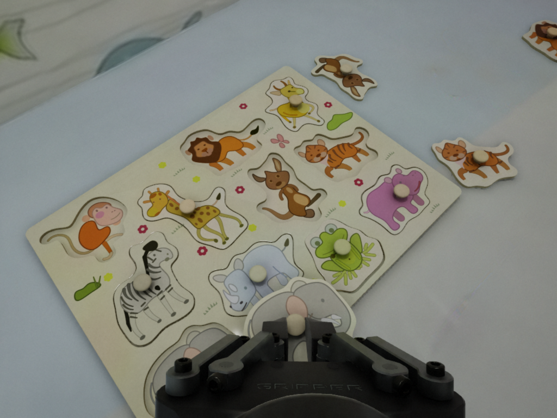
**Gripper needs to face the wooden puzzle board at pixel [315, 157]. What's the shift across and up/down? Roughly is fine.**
Right 2 cm, up 12 cm

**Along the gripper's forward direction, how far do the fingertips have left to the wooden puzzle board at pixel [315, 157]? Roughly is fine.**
~10 cm

